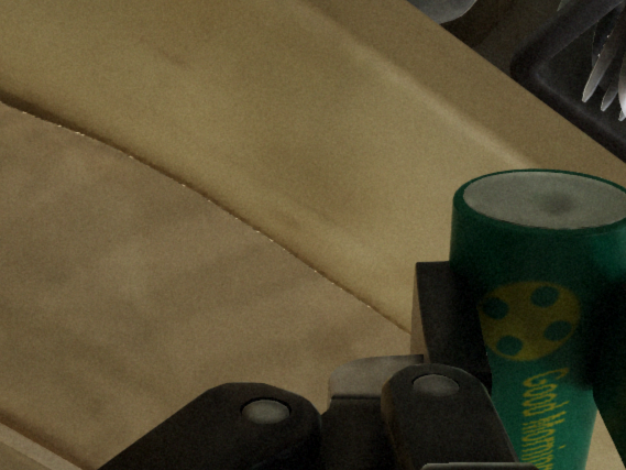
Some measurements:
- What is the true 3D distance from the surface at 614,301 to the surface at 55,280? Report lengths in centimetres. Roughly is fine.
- It comes to 18 centimetres.
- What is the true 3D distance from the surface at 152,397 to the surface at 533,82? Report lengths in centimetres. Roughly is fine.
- It comes to 18 centimetres.
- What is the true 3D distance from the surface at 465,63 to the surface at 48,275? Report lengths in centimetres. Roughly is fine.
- It comes to 12 centimetres.
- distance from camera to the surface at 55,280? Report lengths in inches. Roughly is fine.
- Approximately 12 inches.
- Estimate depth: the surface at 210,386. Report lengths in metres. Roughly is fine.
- 0.33 metres or so.
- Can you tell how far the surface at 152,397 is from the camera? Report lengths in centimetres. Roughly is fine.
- Approximately 34 centimetres.
